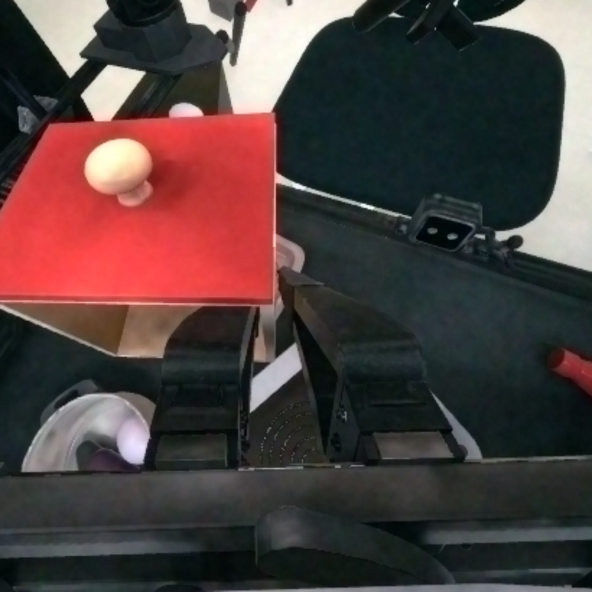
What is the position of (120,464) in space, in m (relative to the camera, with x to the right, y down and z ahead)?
(-0.155, 0.133, 0.269)

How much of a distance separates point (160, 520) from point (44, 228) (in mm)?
104

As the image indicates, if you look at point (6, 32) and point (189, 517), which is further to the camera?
point (6, 32)

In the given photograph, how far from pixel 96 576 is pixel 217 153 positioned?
0.13 m

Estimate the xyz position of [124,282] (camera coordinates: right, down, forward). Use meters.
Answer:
(-0.058, -0.007, 0.093)

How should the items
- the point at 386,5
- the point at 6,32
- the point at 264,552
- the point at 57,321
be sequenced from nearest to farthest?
the point at 264,552
the point at 57,321
the point at 386,5
the point at 6,32

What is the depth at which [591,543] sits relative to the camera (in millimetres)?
91

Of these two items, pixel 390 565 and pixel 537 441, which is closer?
pixel 390 565

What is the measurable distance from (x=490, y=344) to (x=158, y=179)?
325 millimetres

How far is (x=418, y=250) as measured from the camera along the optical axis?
0.35m

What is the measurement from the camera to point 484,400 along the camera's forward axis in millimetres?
318

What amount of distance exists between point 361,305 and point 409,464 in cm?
4.3

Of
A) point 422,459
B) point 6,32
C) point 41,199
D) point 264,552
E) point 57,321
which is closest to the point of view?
point 264,552

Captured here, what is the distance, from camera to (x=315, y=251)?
345 mm

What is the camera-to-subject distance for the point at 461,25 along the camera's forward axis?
247 millimetres

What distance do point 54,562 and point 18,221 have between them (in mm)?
105

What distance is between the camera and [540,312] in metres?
0.34

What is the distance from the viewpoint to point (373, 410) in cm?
7.7

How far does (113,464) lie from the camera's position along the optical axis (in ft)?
0.88

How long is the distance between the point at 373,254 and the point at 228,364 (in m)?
0.29

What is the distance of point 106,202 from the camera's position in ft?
0.34

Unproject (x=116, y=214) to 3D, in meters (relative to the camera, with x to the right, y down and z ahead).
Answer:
(-0.070, -0.033, 0.101)

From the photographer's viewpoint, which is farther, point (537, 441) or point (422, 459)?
point (537, 441)
